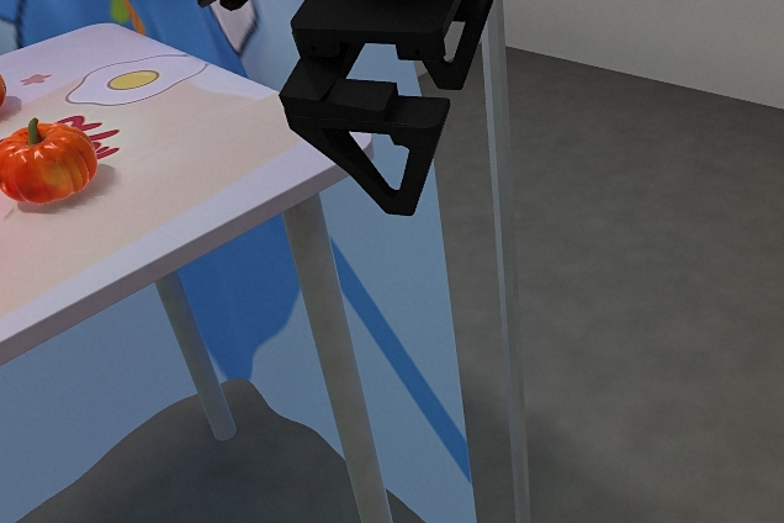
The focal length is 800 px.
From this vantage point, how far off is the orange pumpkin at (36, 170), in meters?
Around 0.65 m.
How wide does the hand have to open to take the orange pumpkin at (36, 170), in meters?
Around 0.08 m.
